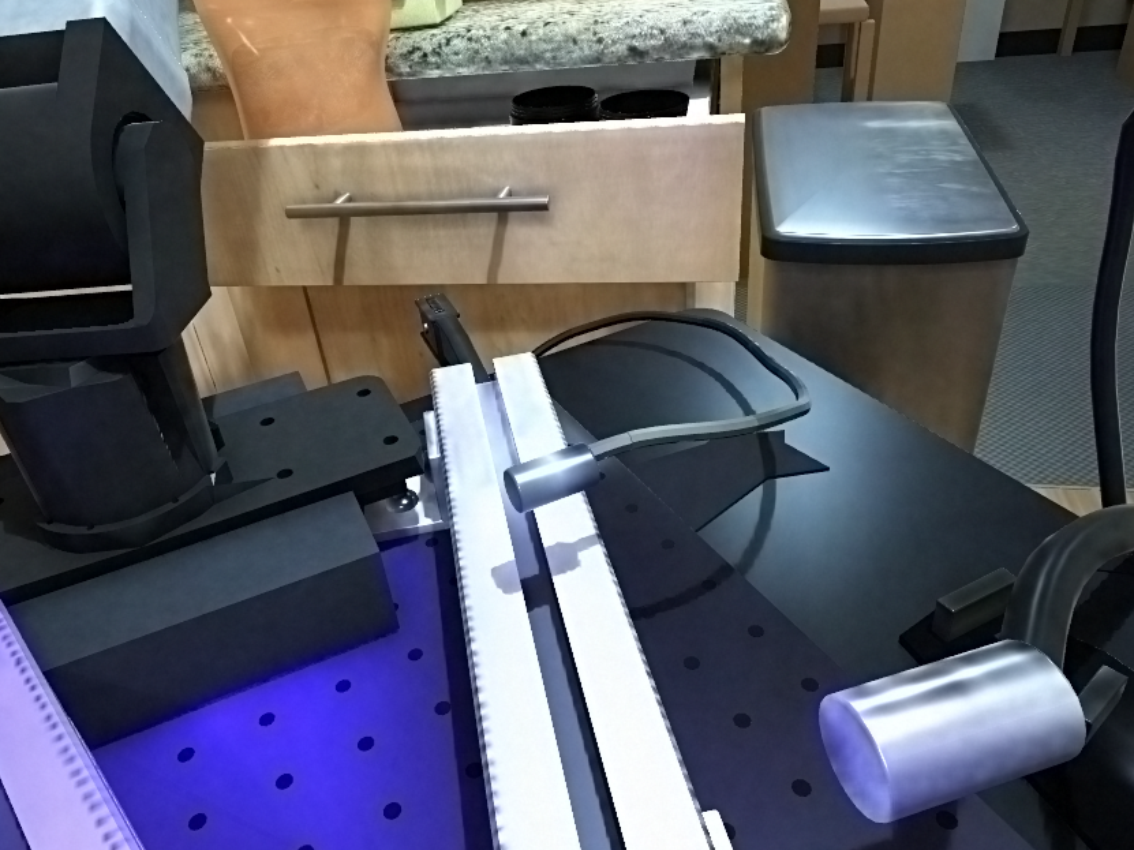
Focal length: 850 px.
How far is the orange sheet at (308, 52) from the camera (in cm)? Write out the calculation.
Actual size ≈ 13.2 cm
Endpoints: (219, 59), (387, 46)
Size in the image = √((387 - 219)² + (59 - 46)²) = 169 px
Depth = focal length × actual size / size in the image = 850 × 13.2 / 169 = 66.4 cm
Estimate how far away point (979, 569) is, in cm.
31.0
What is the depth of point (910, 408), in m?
0.874
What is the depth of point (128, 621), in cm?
26.4
